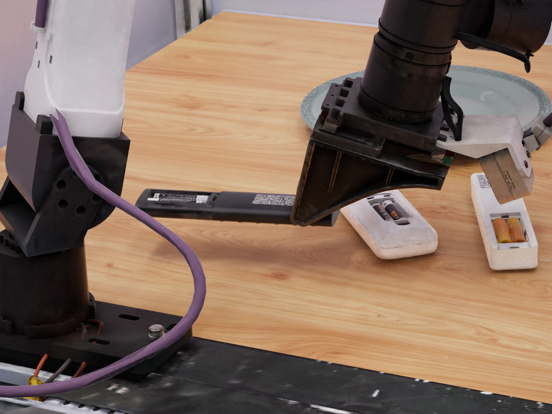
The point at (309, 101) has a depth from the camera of 1.70 m.
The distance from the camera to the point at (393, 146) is 1.40 m.
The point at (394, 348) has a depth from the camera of 1.29 m.
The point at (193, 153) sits 1.64 m from the camera.
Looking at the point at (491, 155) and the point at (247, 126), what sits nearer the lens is the point at (491, 155).
